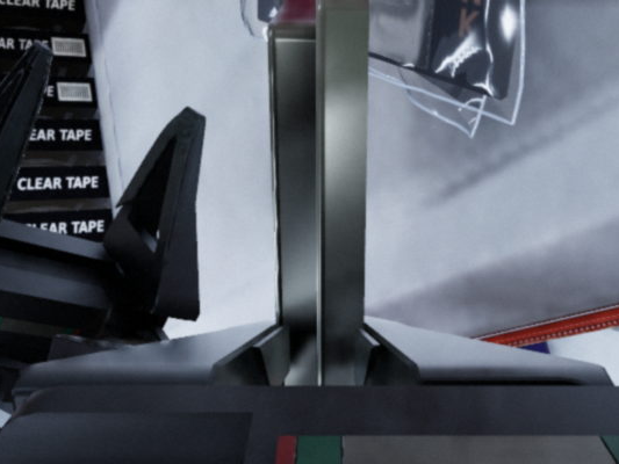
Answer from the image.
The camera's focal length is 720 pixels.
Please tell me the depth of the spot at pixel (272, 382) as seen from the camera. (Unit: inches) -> Roughly 4.1 in.
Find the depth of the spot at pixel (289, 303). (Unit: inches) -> Around 5.0 in.
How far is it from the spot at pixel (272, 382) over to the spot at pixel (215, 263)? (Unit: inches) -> About 12.9 in.
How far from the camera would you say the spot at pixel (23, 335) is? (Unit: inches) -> Its depth is about 10.0 in.
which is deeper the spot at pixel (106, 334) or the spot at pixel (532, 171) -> The spot at pixel (106, 334) is deeper.
